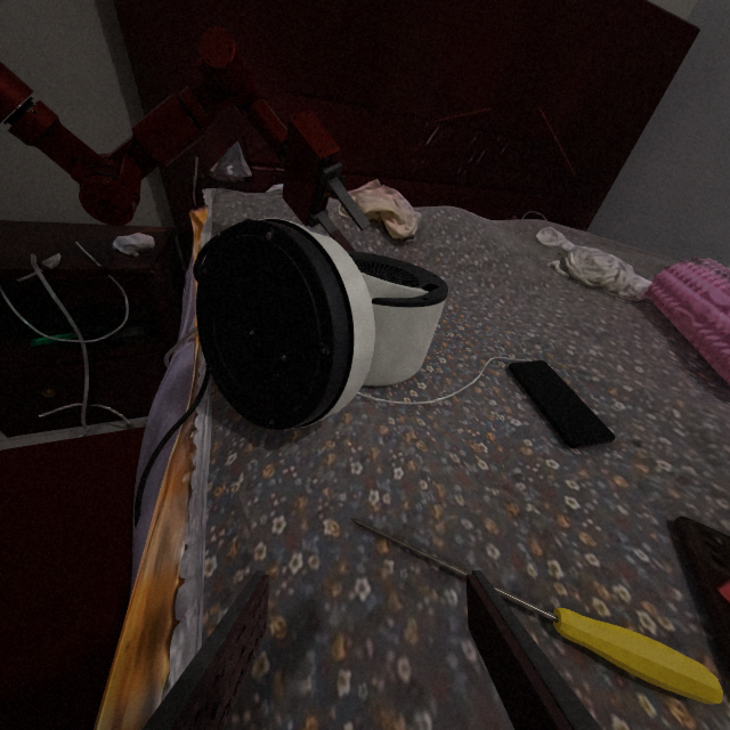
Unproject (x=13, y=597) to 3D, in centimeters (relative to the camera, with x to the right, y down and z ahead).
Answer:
(-44.5, 29.3, 35.3)

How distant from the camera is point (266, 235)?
0.716 feet

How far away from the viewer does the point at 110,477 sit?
481mm

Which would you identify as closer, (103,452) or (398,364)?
(398,364)

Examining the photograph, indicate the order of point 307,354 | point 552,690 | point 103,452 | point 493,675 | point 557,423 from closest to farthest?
1. point 552,690
2. point 493,675
3. point 307,354
4. point 557,423
5. point 103,452

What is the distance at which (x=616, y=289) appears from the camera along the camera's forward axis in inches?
28.24

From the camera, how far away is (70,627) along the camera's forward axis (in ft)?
1.11

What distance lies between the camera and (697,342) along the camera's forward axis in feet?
1.80

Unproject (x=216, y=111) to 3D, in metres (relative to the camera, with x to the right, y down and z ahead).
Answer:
(-0.245, -0.418, 0.461)

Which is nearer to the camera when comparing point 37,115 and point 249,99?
point 37,115

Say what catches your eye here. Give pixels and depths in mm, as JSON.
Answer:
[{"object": "black phone", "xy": [567, 420], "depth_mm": 362}, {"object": "white crumpled cloth", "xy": [611, 277], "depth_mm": 729}, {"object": "black appliance cord", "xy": [156, 449], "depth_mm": 328}, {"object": "yellow handled screwdriver", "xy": [615, 640], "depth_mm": 185}, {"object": "cream crumpled cloth", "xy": [400, 216], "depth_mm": 671}]

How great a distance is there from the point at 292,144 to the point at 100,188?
0.946ft

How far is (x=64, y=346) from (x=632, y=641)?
115.8cm

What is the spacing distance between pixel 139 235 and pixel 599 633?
1053 mm

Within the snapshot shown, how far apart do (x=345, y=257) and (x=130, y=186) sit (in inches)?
16.50

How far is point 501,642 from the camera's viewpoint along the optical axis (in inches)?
3.17

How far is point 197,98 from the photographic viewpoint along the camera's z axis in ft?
1.48

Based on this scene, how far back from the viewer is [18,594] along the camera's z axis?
1.166ft
